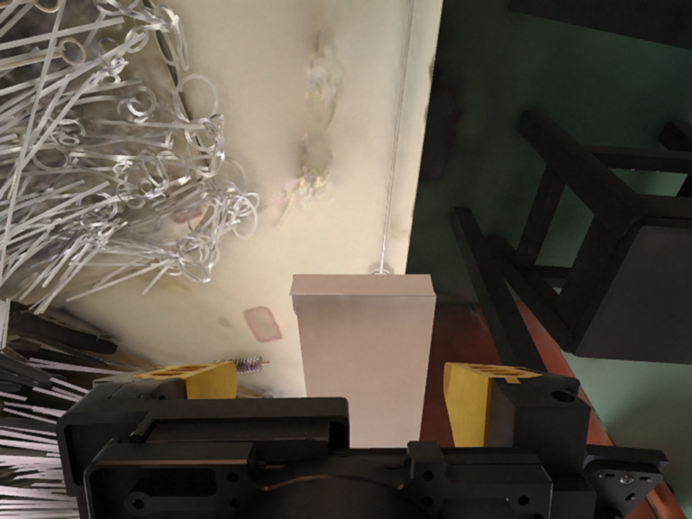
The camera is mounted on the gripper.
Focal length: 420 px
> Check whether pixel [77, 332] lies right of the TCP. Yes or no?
no
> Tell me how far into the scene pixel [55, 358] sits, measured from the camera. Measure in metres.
0.330 m
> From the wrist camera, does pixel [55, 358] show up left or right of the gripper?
left
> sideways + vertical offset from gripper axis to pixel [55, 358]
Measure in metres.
0.228 m left; 0.052 m down
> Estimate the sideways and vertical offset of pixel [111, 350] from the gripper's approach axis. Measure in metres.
0.183 m left; 0.046 m down
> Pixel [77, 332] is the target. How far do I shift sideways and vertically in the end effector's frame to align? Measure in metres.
0.200 m left; 0.026 m down
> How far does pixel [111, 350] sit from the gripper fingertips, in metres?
0.232 m
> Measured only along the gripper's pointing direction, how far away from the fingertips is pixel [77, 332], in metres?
0.123 m
